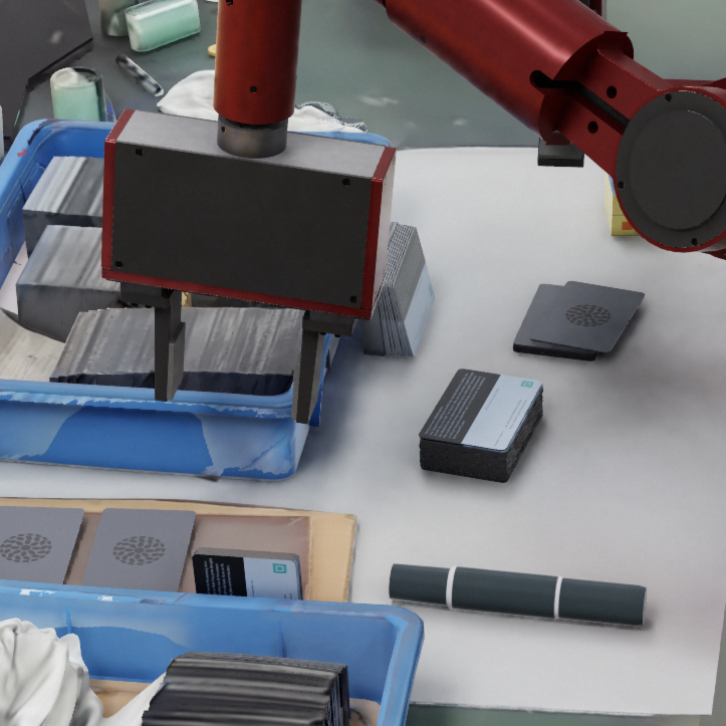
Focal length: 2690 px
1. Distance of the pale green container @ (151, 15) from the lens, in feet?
7.1
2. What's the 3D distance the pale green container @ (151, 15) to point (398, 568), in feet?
2.7
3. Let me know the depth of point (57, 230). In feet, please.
5.8
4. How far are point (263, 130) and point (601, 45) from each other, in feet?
0.7
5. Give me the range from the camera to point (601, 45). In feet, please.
4.2
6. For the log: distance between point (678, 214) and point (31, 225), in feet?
2.2
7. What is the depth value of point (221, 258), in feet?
4.7
